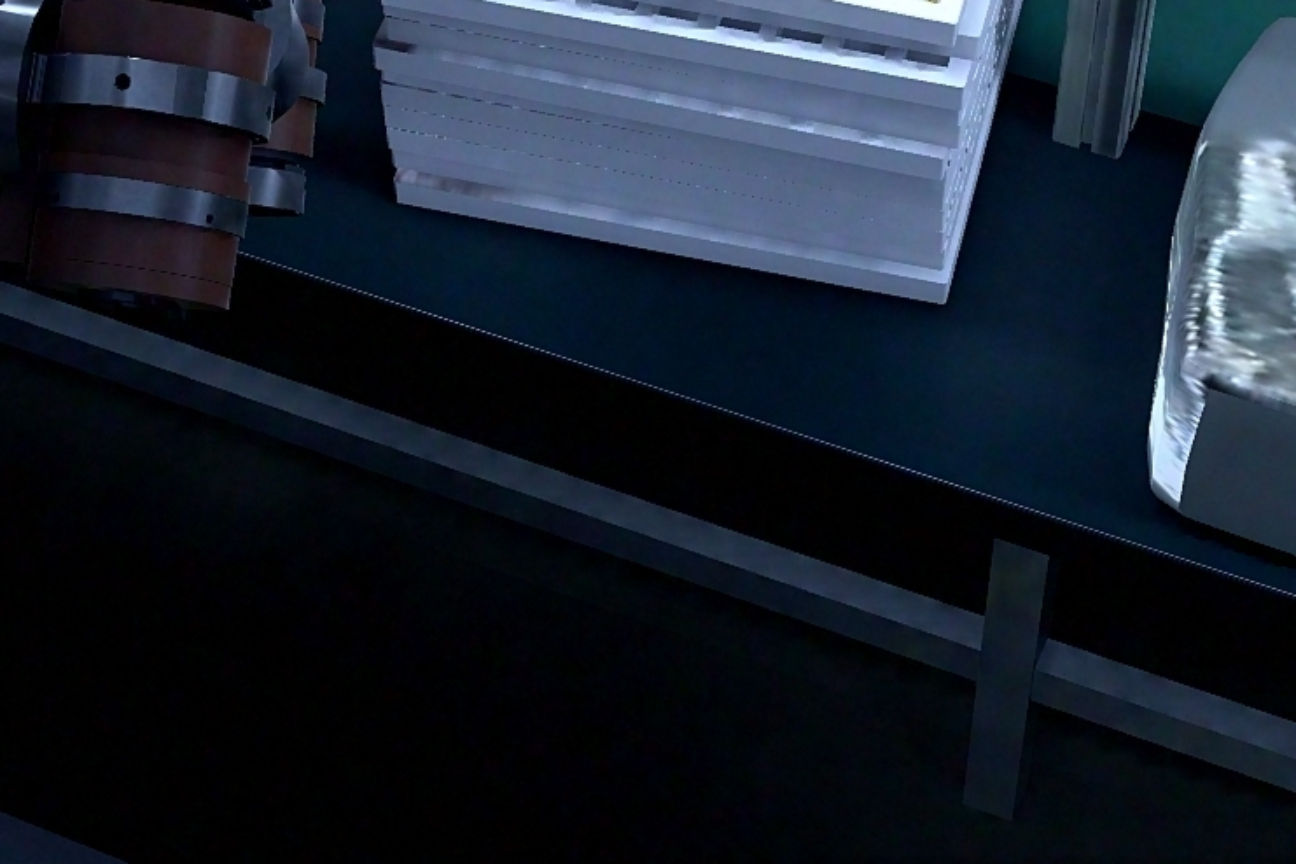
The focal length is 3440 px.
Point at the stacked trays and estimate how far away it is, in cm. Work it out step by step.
Pixel: (926, 167)
Edges: (372, 42), (944, 171)
Apparent size = √((944 − 372)² + (171 − 42)²) = 586 px
True size ≈ 33.9 cm
Depth = focal length × true size / apparent size = 3440 × 33.9 / 586 = 199.0 cm
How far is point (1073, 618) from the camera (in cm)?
278.6
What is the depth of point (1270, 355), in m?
1.833
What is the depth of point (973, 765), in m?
2.631
